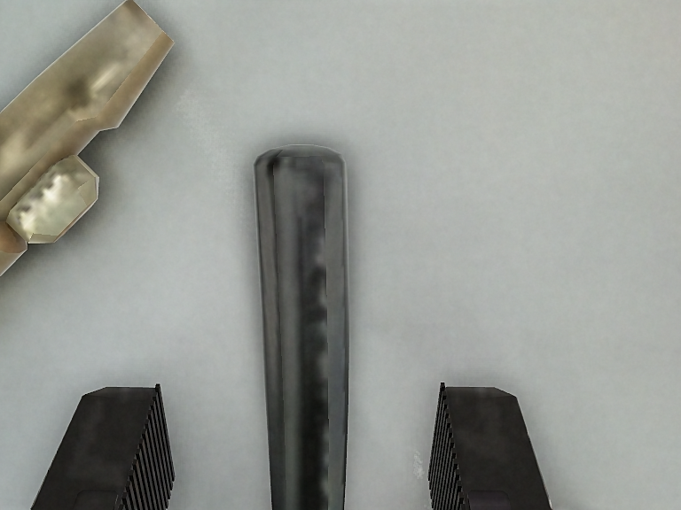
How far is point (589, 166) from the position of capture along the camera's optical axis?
104 mm

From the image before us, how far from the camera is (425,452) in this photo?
0.107 meters

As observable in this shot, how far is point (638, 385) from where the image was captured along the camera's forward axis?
0.349ft

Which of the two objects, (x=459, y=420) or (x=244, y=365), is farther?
(x=244, y=365)

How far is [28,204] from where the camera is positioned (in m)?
0.091

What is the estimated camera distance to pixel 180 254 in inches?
4.11

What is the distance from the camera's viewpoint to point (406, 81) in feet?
0.337

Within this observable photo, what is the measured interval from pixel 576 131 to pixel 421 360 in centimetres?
4.0

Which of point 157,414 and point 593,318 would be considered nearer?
point 157,414

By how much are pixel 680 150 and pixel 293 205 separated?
57 mm

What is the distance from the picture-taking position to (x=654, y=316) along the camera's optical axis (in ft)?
0.347

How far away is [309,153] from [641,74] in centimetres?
4.9

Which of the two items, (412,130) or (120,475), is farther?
(412,130)

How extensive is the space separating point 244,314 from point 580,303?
0.049m

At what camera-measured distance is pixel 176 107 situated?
0.103m

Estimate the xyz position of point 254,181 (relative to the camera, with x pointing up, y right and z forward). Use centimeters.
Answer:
(1.0, -1.2, 10.1)

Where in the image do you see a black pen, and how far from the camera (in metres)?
(308, 182), 0.096 metres

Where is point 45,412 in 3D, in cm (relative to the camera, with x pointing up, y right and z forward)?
(-2.3, -4.4, 10.6)
